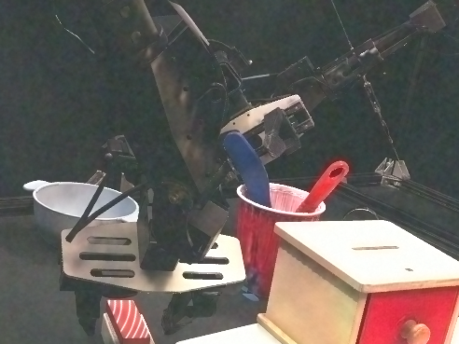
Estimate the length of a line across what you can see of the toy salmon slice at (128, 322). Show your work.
Real size ≈ 2.8 cm
Edges: (113, 329), (141, 318)
Size in pixels = sqrt((141 - 113)^2 + (329 - 318)^2) = 30 px
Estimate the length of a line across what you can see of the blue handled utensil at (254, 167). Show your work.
Real size ≈ 2.8 cm
Edges: (240, 175), (262, 164)
Size in pixels = sqrt((262 - 240)^2 + (175 - 164)^2) = 25 px
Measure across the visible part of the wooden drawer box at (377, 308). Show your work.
Real size ≈ 18.8 cm
Edges: (270, 288), (456, 324)
Size in pixels = sqrt((456 - 270)^2 + (324 - 288)^2) = 189 px
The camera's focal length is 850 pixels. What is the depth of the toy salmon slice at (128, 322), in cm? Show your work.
Depth = focal length * real size / size in pixels = 850 * 2.8 / 30 = 79.3 cm
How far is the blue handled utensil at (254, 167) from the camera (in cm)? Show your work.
Depth = focal length * real size / size in pixels = 850 * 2.8 / 25 = 95.2 cm
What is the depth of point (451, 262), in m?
0.839
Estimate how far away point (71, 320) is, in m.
0.819
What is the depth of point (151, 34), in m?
0.514
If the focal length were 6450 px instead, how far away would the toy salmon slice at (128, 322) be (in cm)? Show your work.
Depth = focal length * real size / size in pixels = 6450 * 2.8 / 30 = 602.0 cm
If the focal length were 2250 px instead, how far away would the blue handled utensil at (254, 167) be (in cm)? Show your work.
Depth = focal length * real size / size in pixels = 2250 * 2.8 / 25 = 252.0 cm
